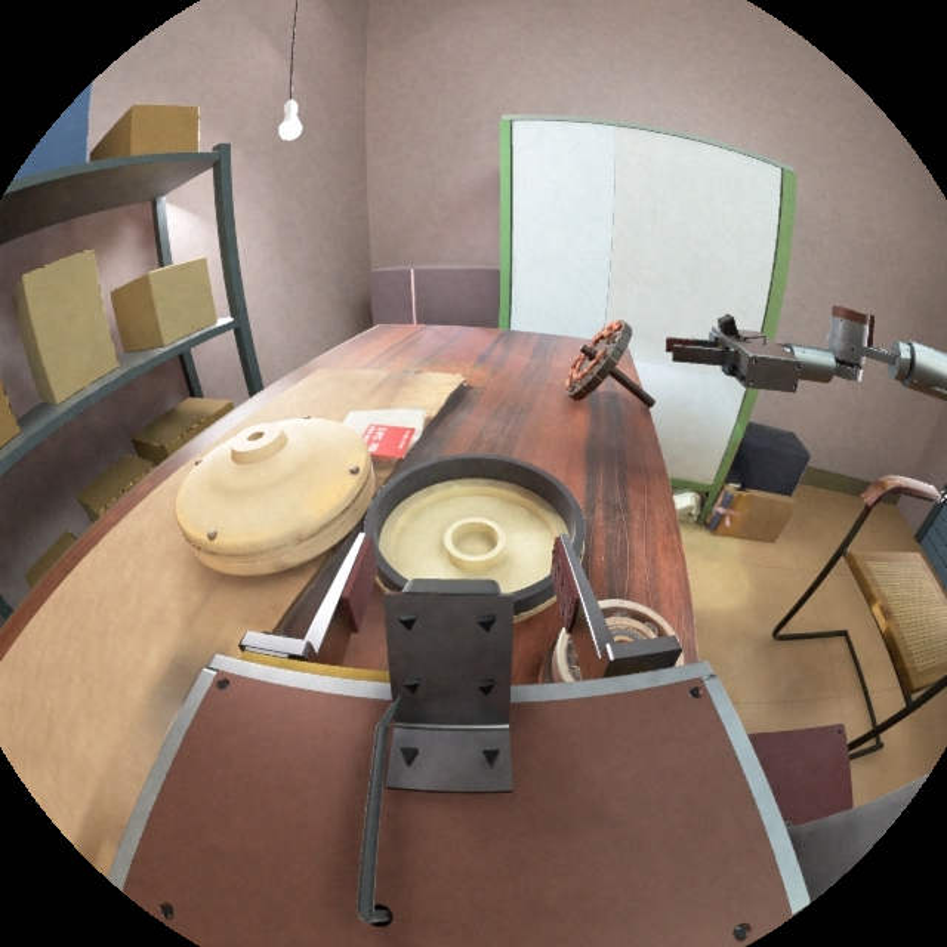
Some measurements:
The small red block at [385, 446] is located 22.0 cm from the end effector's fingertips.
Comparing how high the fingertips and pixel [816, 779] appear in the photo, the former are higher.
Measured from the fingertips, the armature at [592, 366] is 35.5 cm away.
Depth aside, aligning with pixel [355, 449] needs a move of 9.3 cm to the left and 0.0 cm up.
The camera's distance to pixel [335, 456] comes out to 28.4 cm.
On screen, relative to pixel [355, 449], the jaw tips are lower.
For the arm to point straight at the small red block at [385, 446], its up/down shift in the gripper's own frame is 2.1 cm down.
